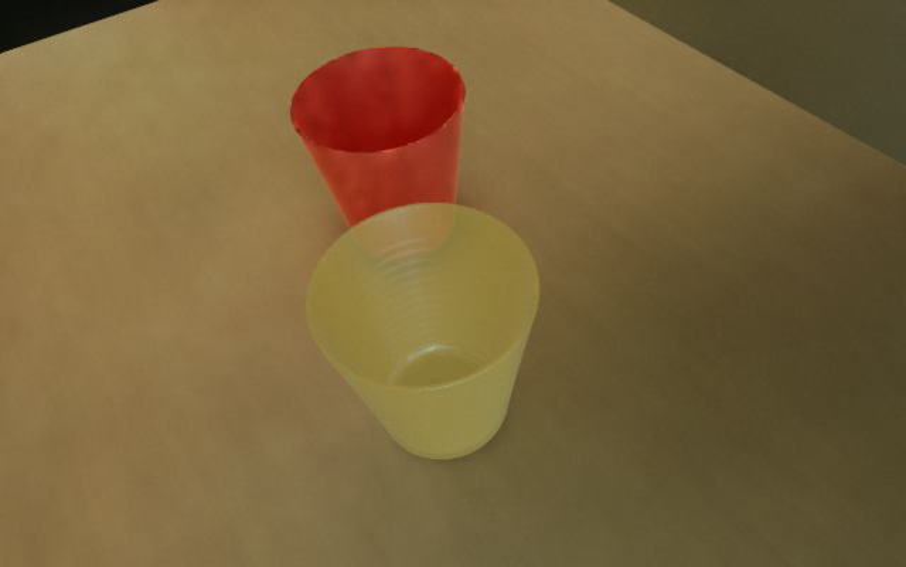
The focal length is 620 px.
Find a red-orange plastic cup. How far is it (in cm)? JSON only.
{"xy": [378, 108], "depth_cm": 31.0}
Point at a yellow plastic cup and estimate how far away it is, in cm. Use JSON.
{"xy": [392, 298], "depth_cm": 25.0}
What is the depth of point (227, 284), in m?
0.318
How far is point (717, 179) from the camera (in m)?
0.336
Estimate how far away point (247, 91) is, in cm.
42.2
